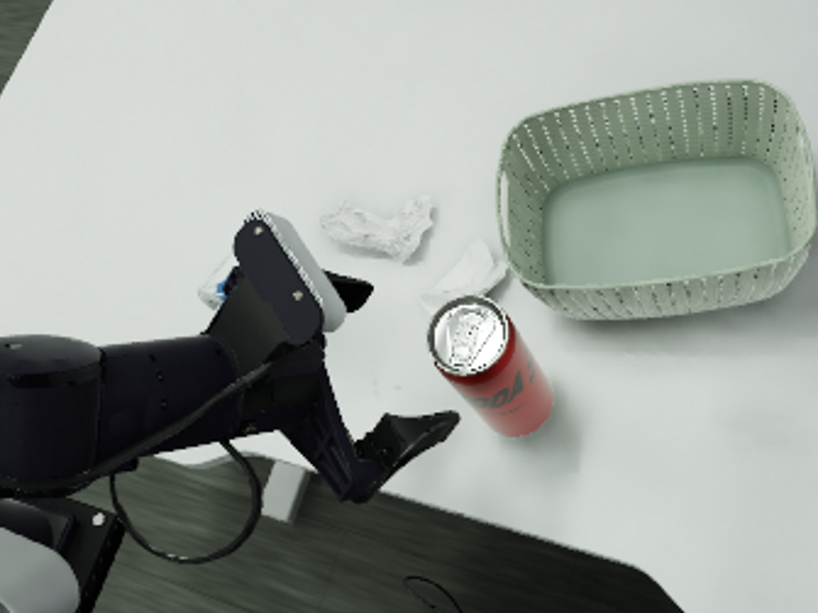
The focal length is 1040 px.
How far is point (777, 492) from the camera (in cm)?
69.1
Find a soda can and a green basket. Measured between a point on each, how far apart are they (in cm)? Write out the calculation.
Soda can: at (523, 406), depth: about 70.5 cm
Green basket: at (672, 235), depth: about 79.4 cm
Gap across the image: about 16.7 cm
Depth gap = 79.4 - 70.5 = 8.9 cm
Total distance = sqrt(gap across the image^2 + depth gap^2) = sqrt(16.7^2 + 8.9^2) = 18.9 cm
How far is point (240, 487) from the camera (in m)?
1.625
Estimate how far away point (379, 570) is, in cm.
150.1
